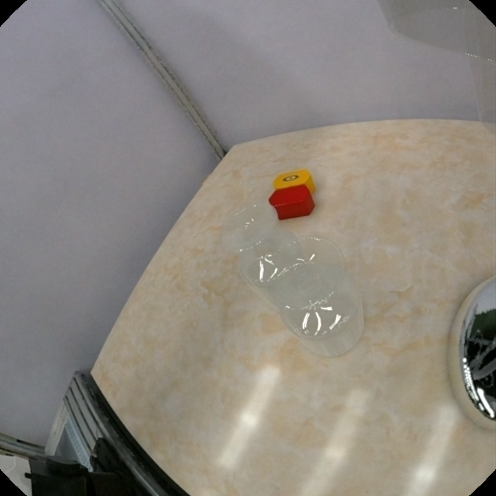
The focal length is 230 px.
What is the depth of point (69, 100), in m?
0.318
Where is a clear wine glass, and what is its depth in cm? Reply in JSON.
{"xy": [296, 270], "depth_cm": 14.4}
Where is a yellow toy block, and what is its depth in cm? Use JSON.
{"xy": [295, 181], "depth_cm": 33.5}
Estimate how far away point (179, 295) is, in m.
0.354
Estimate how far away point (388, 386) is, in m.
0.151
